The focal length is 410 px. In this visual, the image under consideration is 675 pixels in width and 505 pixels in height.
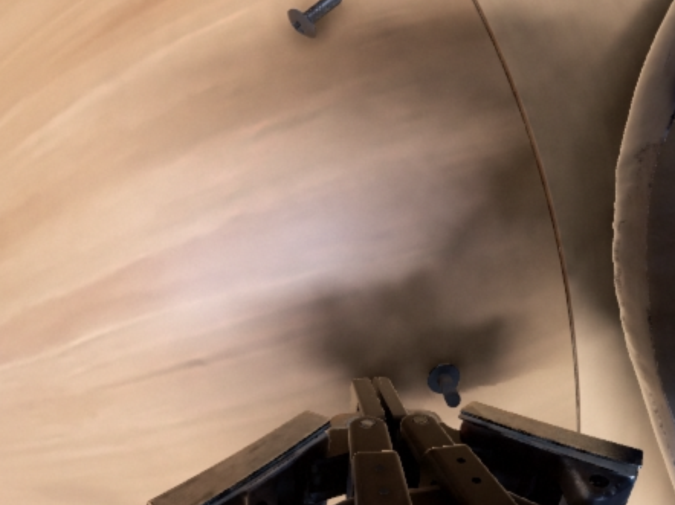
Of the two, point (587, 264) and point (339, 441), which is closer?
point (339, 441)

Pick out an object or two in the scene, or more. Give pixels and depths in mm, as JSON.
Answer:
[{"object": "black screw", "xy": [448, 377], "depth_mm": 166}]

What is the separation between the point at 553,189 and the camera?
157 millimetres

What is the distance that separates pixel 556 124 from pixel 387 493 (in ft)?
0.506

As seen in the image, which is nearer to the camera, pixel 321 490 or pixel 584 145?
pixel 321 490

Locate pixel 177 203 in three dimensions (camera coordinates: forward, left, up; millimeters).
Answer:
(160, 66, 21)

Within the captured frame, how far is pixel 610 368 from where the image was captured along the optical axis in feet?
0.564

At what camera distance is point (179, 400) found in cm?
17.7

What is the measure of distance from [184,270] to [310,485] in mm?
104

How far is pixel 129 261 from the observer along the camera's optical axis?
16.5cm

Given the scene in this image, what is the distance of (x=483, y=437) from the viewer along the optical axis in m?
0.108

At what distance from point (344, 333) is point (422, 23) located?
0.133m

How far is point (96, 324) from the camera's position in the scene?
171 mm

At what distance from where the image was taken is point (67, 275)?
0.546ft

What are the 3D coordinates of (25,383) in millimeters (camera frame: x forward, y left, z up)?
(179, 181, -74)

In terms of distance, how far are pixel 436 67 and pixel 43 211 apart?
18.8cm

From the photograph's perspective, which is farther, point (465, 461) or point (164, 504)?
point (465, 461)

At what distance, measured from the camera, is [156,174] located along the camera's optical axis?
0.158 metres
